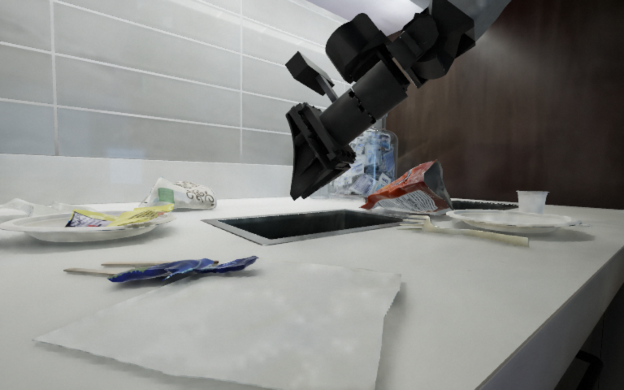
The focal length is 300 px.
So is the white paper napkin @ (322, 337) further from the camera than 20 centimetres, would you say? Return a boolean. false
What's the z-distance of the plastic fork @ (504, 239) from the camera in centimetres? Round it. about 30 centimetres
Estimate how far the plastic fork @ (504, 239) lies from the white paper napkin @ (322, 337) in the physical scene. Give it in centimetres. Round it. about 27 centimetres
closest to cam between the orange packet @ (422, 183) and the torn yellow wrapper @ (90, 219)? the torn yellow wrapper
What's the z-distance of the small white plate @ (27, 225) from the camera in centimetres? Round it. about 30 centimetres
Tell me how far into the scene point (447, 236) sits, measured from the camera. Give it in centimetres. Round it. about 33 centimetres
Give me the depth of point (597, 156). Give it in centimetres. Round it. about 71 centimetres
